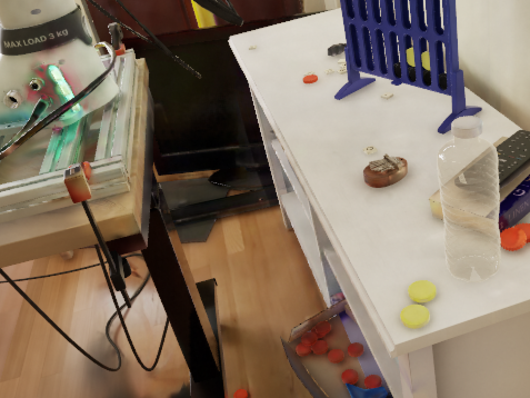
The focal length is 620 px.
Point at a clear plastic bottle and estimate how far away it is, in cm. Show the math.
Pixel: (479, 225)
Edge pixels: (442, 210), (498, 207)
Size in pixels = √((498 − 442)² + (210 − 207)²) = 56 px
Actual size ≈ 6.0 cm
Distance = focal length × actual size / size in pixels = 620 × 6.0 / 56 = 66.4 cm
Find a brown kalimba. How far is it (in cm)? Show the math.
Pixel: (393, 170)
Edge pixels: (364, 181), (406, 160)
Size in pixels = √((406 − 364)² + (181 − 160)²) = 47 px
Actual size ≈ 7.2 cm
Distance = focal length × actual size / size in pixels = 620 × 7.2 / 47 = 95.0 cm
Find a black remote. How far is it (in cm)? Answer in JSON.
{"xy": [522, 152], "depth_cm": 83.9}
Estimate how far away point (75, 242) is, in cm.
79.2
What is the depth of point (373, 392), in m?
1.121
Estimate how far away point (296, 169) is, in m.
1.034
